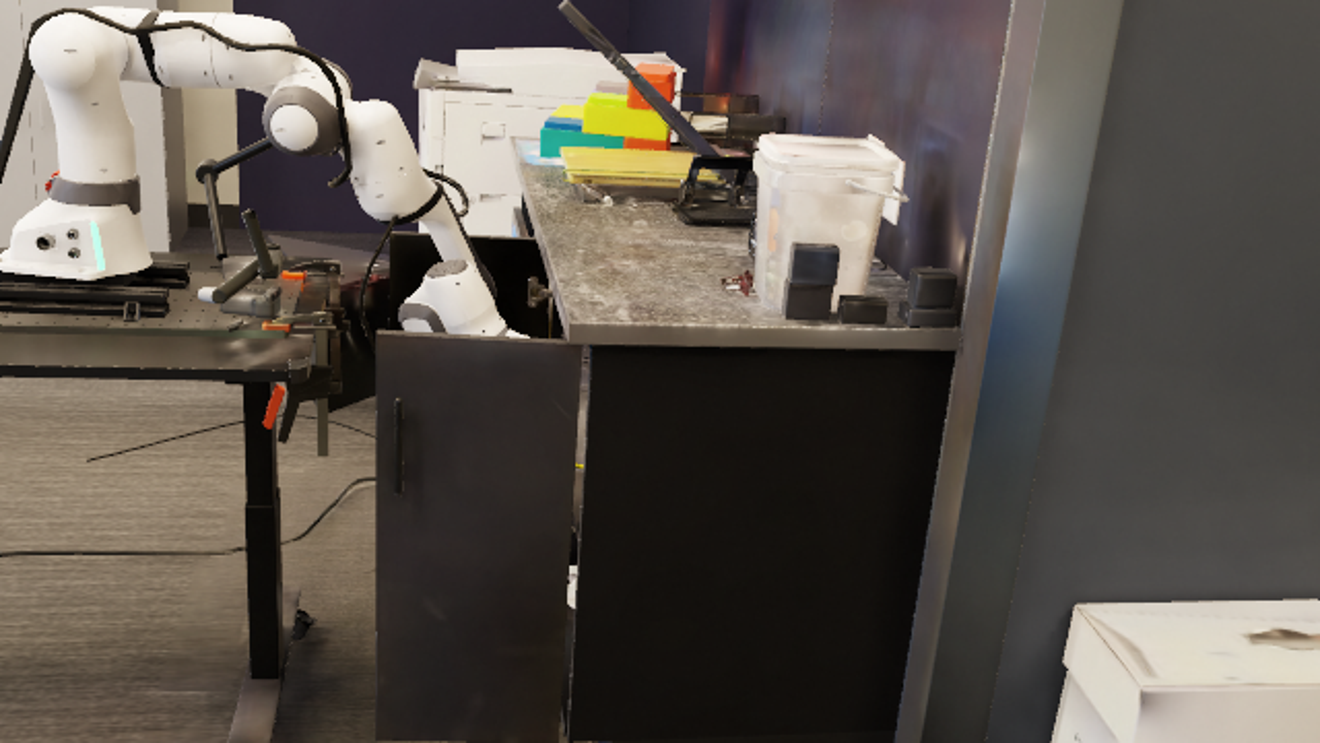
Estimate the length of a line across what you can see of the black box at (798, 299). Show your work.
Actual size ≈ 7.7 cm
Edge pixels: (781, 297), (830, 303)
Apparent size = √((830 − 781)² + (303 − 297)²) = 49 px
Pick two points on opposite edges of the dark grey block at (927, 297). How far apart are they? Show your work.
Actual size ≈ 9.3 cm
Edge pixels: (927, 268), (927, 328)
Apparent size = 328 − 268 = 60 px
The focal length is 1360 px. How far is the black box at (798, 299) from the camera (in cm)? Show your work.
Depth = focal length × actual size ÷ apparent size = 1360 × 7.7 ÷ 49 = 213.7 cm
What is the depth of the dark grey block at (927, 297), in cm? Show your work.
Depth = focal length × actual size ÷ apparent size = 1360 × 9.3 ÷ 60 = 210.8 cm
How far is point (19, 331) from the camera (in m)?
2.02
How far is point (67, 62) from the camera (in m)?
1.91
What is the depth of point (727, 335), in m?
2.06
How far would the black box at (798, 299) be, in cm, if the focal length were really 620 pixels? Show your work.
Depth = focal length × actual size ÷ apparent size = 620 × 7.7 ÷ 49 = 97.4 cm
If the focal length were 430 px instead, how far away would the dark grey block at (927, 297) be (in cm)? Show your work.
Depth = focal length × actual size ÷ apparent size = 430 × 9.3 ÷ 60 = 66.7 cm
